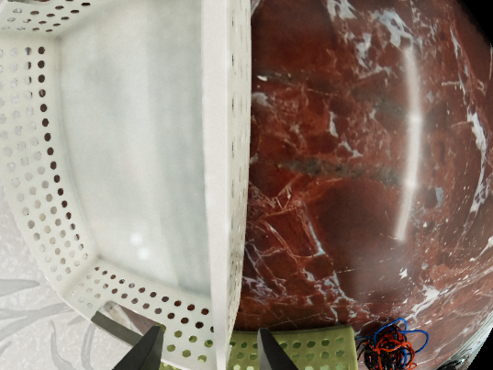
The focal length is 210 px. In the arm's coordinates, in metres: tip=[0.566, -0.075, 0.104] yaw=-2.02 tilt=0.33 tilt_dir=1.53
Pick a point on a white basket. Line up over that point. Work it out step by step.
White basket: at (128, 155)
Where the gripper would land: (242, 250)
Offset right in the image ≈ -0.094 m
Offset up in the image ≈ 0.064 m
Image right, in the arm's axes = (cos(yaw), sin(yaw)) = (cos(-2.02), sin(-2.02)) = (-0.434, -0.901)
Image up, in the arm's axes = (-sin(yaw), cos(yaw)) = (0.901, -0.434)
Move = offset right × image right + offset up × image up = -0.094 × (-0.434, -0.901) + 0.064 × (0.901, -0.434) = (0.098, 0.057) m
Goal = tip + move = (0.566, -0.075) + (0.098, 0.057) = (0.664, -0.018) m
Distance to move = √(0.098² + 0.057²) = 0.113 m
Already lined up (within 0.02 m)? 0.113 ≥ 0.02, so no
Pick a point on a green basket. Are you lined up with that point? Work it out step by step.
Green basket: at (287, 340)
Where the gripper would land: (242, 250)
Offset right in the image ≈ 0.060 m
Offset up in the image ≈ -0.115 m
Image right, in the arm's axes = (cos(yaw), sin(yaw)) = (cos(-2.02), sin(-2.02)) = (-0.434, -0.901)
Image up, in the arm's axes = (-sin(yaw), cos(yaw)) = (0.901, -0.434)
Move = offset right × image right + offset up × image up = 0.060 × (-0.434, -0.901) + (-0.115) × (0.901, -0.434) = (-0.130, -0.004) m
Goal = tip + move = (0.566, -0.075) + (-0.130, -0.004) = (0.436, -0.079) m
Distance to move = √((-0.130)² + (-0.004)²) = 0.130 m
Lined up (within 0.02 m)? 0.130 ≥ 0.02, so no
